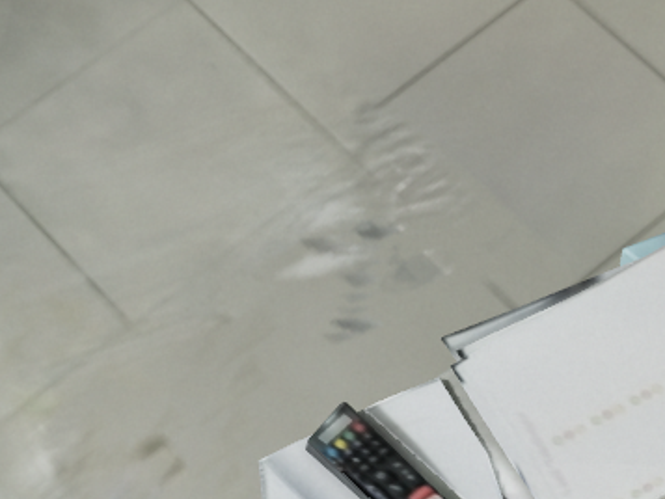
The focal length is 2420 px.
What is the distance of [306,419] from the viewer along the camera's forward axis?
2.482 meters

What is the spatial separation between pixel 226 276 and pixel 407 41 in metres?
0.351

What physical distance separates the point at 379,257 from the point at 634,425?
0.999m

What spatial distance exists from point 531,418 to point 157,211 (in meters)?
1.089

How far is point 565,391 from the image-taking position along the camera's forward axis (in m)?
1.598

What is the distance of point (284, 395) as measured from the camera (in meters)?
2.498

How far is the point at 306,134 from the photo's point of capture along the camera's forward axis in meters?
2.654

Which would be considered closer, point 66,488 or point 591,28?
point 66,488

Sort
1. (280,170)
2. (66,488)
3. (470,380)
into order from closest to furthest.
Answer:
(470,380), (66,488), (280,170)

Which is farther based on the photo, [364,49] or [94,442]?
[364,49]

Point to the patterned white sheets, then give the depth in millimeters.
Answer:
[636, 367], 1603 millimeters

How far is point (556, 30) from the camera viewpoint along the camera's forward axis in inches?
106.03

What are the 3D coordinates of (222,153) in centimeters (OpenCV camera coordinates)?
(-12.1, -10.5, 265.1)

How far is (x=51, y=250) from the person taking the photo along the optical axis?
260.9cm

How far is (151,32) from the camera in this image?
273.9cm

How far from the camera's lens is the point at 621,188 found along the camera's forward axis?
2.586 meters

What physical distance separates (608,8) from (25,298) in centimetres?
72.4

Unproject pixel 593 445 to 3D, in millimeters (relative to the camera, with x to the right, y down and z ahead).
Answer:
(171, 129, 1583)
